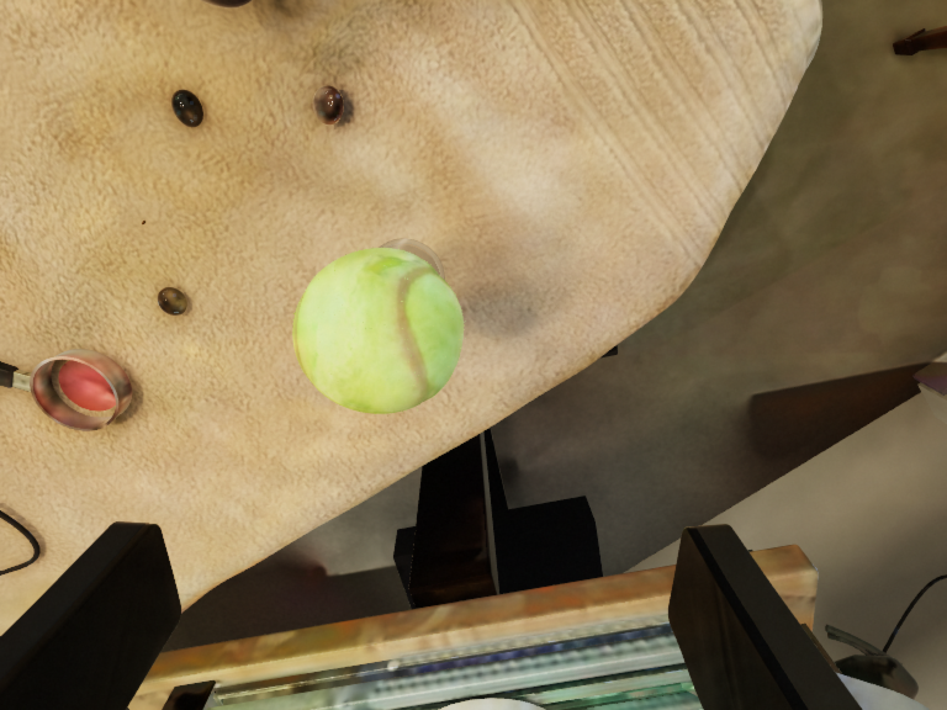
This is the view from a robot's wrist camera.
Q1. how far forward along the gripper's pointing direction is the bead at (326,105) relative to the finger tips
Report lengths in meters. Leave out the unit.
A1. 0.174

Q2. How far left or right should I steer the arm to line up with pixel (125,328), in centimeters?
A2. left by 18.5

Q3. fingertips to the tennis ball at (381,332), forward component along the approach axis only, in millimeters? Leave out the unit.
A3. 76

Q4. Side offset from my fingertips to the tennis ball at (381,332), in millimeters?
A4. left by 22

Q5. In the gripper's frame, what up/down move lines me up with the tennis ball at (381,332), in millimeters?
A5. up by 12

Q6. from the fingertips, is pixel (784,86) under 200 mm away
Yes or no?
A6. no

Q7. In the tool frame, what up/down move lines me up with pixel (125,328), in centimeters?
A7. down by 2.4

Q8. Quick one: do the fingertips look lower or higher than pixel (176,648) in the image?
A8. higher

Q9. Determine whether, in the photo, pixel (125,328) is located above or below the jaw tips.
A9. above

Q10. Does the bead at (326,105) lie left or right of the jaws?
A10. left

